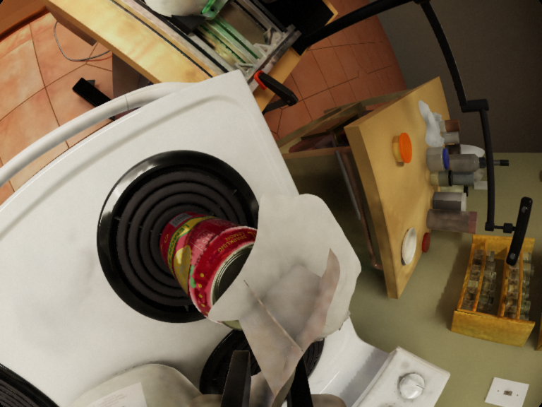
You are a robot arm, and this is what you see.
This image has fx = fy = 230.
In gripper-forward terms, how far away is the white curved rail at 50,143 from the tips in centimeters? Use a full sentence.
Along the tool axis, the white curved rail at 50,143 sits beyond the tool tip by 9.8 cm.
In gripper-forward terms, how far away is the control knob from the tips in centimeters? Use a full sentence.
Along the tool axis, the control knob sits beyond the tool tip by 17.1 cm.
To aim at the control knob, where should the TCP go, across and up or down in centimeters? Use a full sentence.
The alignment correction needed for the control knob in the gripper's frame is 24.6 cm to the right and 27.0 cm down.
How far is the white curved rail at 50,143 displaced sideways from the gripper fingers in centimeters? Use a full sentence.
The lateral offset of the white curved rail at 50,143 from the gripper fingertips is 26.0 cm to the left.
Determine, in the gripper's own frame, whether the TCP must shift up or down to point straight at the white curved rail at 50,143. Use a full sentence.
For pointing at the white curved rail at 50,143, the required vertical shift in the tool frame is up.
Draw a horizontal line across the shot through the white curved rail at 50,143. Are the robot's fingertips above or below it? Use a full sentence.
In the shot, the robot's fingertips are below the white curved rail at 50,143.
